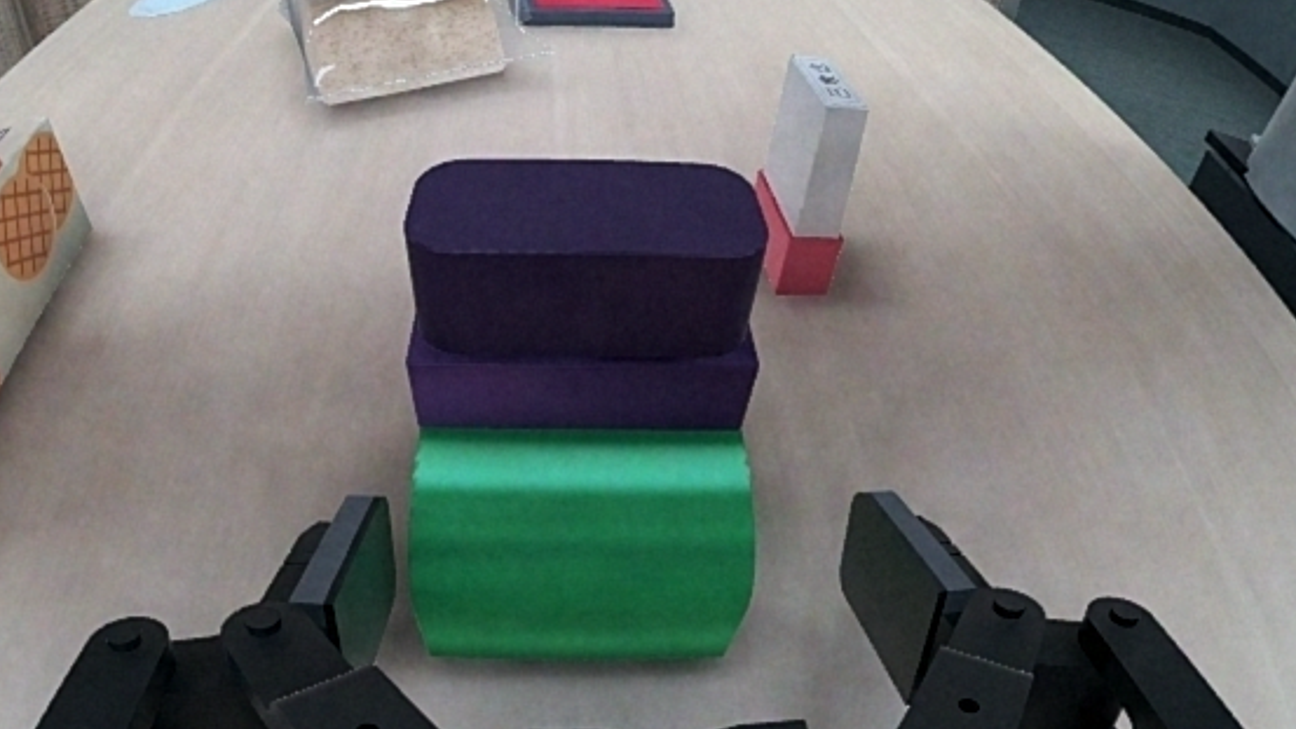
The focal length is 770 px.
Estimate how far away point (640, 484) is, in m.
0.136
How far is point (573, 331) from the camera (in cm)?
12.7
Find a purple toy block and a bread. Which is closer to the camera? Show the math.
Purple toy block: at (633, 240), depth ≈ 11.7 cm
Bread: at (397, 29), depth ≈ 29.2 cm
Comparison: 11.7 < 29.2
Answer: purple toy block
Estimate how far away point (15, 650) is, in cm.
14.3
